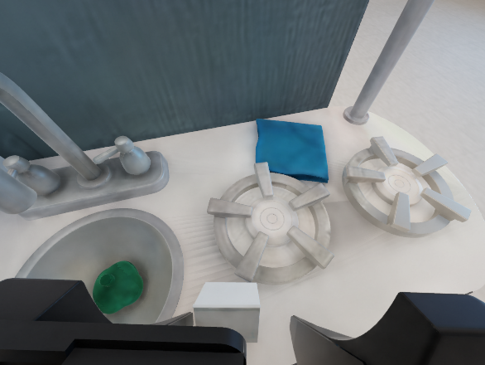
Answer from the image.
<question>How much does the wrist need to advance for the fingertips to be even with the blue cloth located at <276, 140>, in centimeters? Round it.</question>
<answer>~19 cm.</answer>
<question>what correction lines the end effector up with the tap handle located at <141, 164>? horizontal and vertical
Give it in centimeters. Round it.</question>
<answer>Left: 12 cm; up: 9 cm.</answer>
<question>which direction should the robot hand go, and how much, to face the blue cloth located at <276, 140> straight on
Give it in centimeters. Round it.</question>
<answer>Right: 4 cm; up: 11 cm.</answer>
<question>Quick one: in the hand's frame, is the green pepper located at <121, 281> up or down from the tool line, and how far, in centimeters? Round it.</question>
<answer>Down: 3 cm.</answer>
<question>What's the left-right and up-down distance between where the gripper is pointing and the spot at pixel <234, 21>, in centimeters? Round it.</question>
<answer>Left: 1 cm; up: 23 cm.</answer>
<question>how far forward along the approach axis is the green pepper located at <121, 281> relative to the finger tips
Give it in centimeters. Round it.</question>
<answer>~7 cm.</answer>
